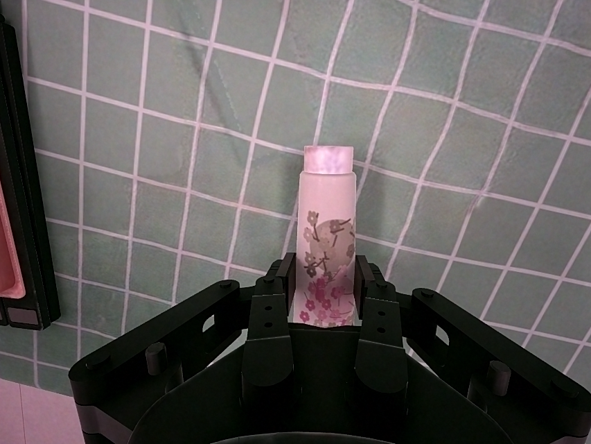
Do I correct left or right to get aligned with the black folding stand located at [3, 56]? Format: JSON
Answer: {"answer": "left"}
What's the forward offset of the black folding stand from the fingertips along the tool axis in cm? Format: JSON
Answer: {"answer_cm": 2.7}
